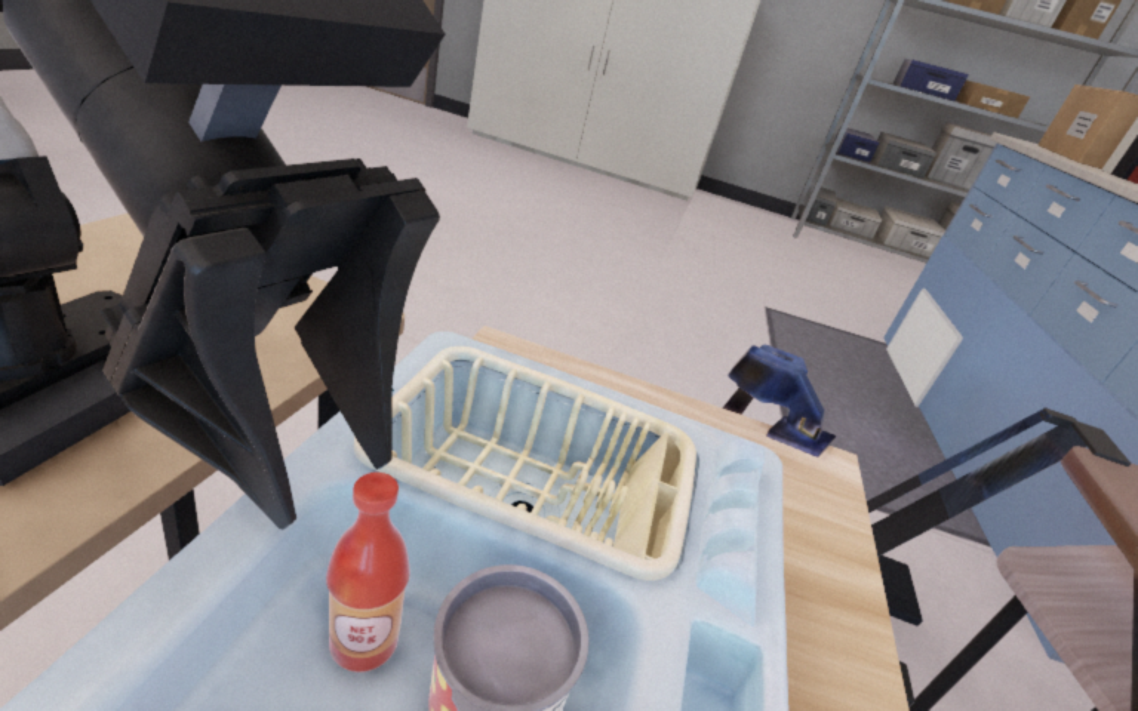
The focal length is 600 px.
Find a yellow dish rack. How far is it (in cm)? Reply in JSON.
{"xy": [642, 526], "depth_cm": 32.9}
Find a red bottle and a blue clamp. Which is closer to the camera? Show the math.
Red bottle: pixel (354, 562), depth ≈ 24.6 cm
Blue clamp: pixel (790, 385), depth ≈ 56.8 cm
Comparison: 24.6 < 56.8
Closer to the camera: red bottle
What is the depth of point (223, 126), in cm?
20.5
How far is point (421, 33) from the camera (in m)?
0.20
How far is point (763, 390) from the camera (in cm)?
57.6
